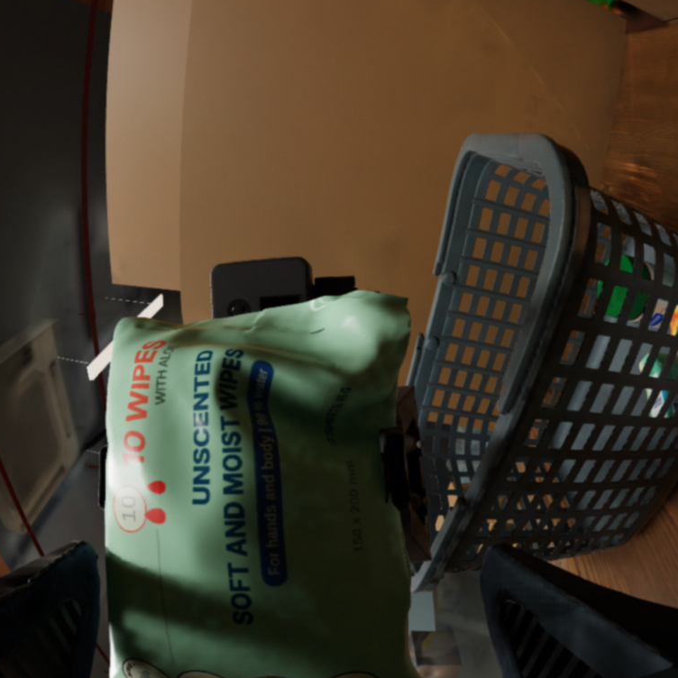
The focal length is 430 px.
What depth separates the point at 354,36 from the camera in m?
0.516

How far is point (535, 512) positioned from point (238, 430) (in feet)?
1.128

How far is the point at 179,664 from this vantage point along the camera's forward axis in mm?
68

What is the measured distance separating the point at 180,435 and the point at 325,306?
0.046m

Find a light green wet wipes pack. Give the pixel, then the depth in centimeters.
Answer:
(299,590), 7.4 centimeters

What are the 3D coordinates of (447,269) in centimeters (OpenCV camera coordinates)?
(13.3, -8.5, 51.3)

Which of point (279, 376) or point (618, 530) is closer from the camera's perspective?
point (279, 376)

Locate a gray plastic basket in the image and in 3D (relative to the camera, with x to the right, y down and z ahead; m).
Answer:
(597,435), at (0.205, 0.073, 0.296)

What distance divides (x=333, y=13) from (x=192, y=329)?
60.9 centimetres

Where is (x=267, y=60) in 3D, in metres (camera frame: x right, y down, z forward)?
(-0.097, -0.407, 0.537)

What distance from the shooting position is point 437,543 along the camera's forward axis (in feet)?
1.085

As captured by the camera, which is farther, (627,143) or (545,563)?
(627,143)

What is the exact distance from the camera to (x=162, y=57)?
0.533 m

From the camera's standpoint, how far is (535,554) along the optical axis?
36.8cm

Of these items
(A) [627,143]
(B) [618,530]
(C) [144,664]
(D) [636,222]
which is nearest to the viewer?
(C) [144,664]

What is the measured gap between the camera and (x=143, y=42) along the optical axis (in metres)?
0.522

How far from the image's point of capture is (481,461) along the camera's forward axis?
301mm

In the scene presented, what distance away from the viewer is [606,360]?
0.266 m

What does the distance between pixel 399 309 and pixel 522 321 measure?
0.488 metres
